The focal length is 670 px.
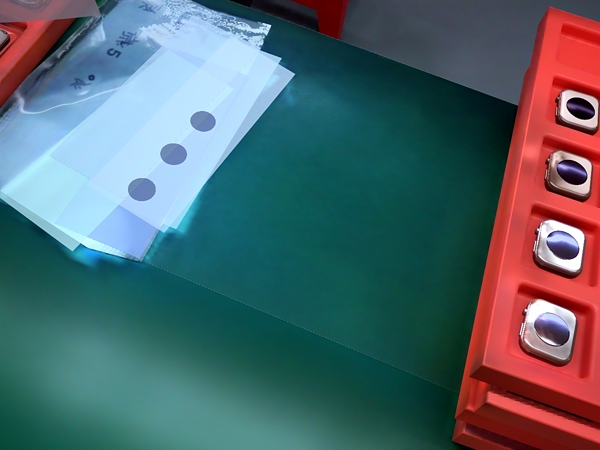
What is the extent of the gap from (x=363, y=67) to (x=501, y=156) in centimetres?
17.8

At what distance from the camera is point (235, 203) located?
627 millimetres

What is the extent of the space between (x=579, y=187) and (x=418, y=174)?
0.164 meters

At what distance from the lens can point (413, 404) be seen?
21.64 inches

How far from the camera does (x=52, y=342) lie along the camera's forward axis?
21.22 inches

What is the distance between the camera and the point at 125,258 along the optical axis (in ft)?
1.913

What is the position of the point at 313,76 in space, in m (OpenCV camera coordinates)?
(0.015, -0.160, 0.722)

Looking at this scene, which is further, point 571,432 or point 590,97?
point 590,97

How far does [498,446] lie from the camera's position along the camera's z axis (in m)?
0.514

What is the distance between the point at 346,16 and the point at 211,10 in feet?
3.919

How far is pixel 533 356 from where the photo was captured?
1.562 ft

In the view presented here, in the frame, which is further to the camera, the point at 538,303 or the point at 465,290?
the point at 465,290

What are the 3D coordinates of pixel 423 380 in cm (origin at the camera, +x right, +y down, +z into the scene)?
(10.3, 13.0, 56.1)

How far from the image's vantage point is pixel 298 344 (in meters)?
0.564

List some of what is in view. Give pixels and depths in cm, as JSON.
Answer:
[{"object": "watch", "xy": [560, 250], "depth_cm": 51.7}, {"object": "pale blue film strip", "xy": [248, 76], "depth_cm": 70.0}, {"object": "translucent sheet", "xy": [48, 189], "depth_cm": 60.3}]

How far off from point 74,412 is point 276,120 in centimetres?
33.7

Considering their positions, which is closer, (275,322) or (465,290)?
(275,322)

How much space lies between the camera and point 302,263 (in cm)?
60.3
